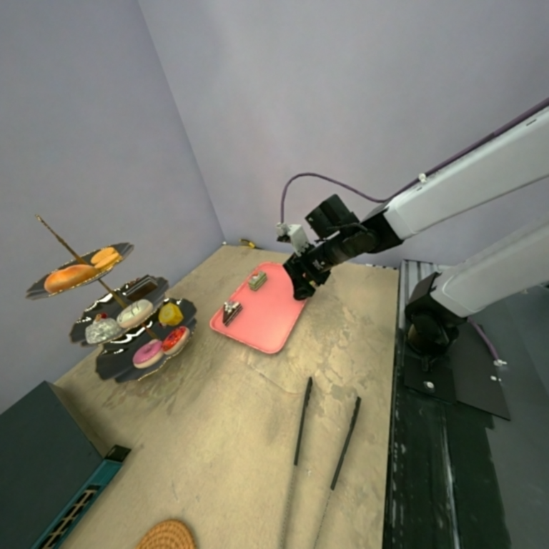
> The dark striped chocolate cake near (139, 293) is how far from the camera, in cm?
Roughly 45.6 centimeters.
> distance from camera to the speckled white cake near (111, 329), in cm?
Roughly 36.6 centimeters.
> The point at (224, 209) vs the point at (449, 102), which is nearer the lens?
The point at (449, 102).
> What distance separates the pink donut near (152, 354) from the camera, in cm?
Roughly 43.5 centimeters.
